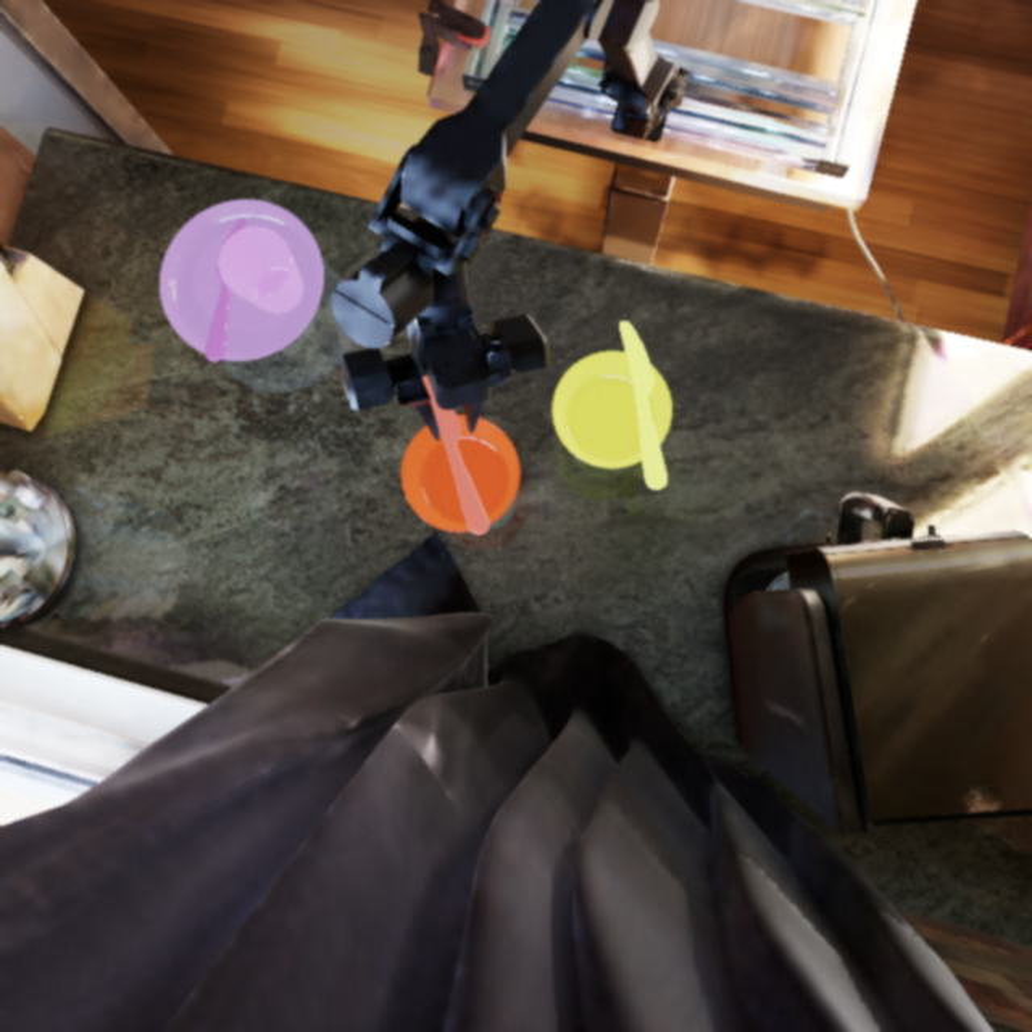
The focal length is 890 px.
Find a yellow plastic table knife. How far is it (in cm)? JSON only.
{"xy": [647, 426], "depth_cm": 87.8}
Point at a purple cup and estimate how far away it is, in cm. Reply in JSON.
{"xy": [266, 287], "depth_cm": 100.3}
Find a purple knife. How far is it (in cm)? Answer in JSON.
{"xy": [215, 352], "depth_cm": 97.2}
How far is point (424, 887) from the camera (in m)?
0.459
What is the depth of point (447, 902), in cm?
47.4
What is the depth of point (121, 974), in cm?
33.4
